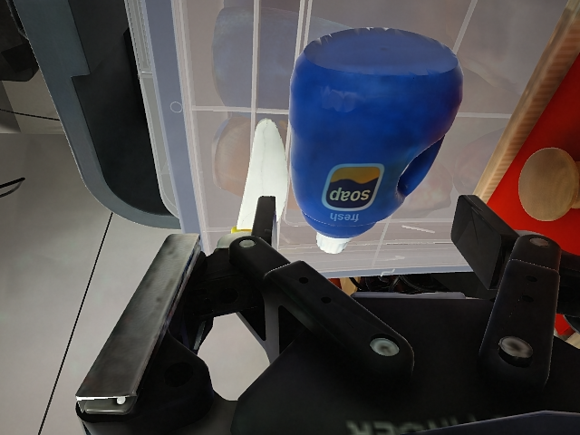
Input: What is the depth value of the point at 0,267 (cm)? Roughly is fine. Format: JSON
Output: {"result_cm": 93}
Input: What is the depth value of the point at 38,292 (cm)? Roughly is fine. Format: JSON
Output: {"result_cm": 89}
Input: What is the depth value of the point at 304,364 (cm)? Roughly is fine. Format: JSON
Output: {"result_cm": 8}
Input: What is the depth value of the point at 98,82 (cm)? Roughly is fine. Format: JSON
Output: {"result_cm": 28}
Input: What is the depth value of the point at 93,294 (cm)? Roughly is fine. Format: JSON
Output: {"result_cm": 89}
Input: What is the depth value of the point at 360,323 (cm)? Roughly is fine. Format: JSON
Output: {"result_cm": 8}
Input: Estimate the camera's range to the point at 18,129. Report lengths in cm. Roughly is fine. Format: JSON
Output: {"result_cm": 130}
